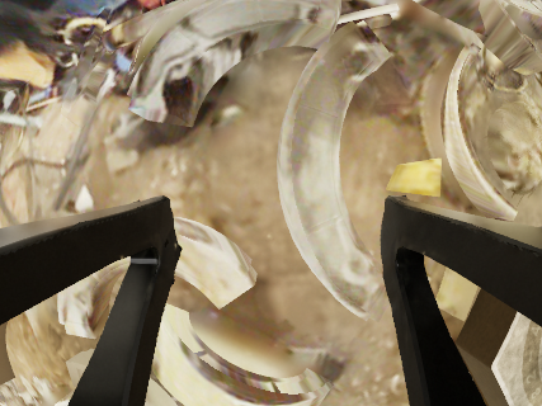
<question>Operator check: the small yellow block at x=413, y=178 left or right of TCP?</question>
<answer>right</answer>
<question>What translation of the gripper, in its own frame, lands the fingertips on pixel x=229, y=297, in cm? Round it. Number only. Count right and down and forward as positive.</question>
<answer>(-2, 7, 4)</answer>
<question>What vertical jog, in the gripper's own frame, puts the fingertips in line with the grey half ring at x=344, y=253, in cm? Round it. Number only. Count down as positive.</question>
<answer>5</answer>
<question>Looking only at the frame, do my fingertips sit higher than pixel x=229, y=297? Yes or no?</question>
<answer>yes</answer>
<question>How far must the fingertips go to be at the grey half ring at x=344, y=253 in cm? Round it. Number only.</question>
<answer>7</answer>
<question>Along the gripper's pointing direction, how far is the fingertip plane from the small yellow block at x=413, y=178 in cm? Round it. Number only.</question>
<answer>8</answer>
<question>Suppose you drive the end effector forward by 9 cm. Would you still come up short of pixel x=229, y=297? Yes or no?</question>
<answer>no</answer>
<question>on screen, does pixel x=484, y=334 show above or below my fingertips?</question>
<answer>below</answer>
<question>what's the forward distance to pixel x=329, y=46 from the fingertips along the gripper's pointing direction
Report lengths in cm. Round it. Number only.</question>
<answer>9</answer>
